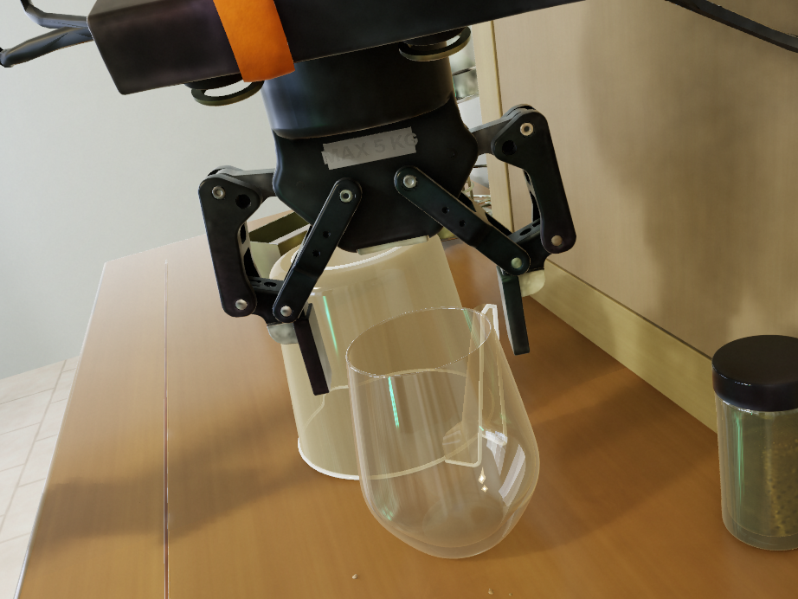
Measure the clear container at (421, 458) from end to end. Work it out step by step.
True size ≈ 12.0 cm
Opposite edges: (398, 315), (478, 553)
Size in pixels = √((478 - 398)² + (553 - 315)²) = 251 px
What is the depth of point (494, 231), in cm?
32.1
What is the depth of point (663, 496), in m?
0.392
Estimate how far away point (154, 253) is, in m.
1.033
